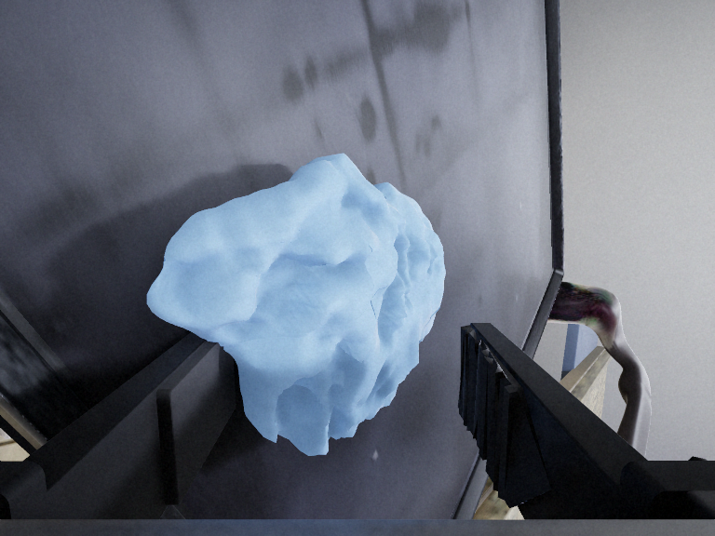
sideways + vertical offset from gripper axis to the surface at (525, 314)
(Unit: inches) right: 7.5 in and down: 3.1 in
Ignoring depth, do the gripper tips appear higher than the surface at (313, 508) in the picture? yes
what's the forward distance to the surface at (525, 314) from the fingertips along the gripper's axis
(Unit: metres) approximately 0.341 m
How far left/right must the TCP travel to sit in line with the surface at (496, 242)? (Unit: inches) right: 4.9 in
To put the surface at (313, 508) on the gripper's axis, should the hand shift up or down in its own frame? down
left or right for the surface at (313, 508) left
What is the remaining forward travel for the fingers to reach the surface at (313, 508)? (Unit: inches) approximately 2.1 in
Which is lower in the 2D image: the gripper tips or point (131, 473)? point (131, 473)
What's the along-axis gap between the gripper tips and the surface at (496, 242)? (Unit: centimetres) approximately 24.8 cm
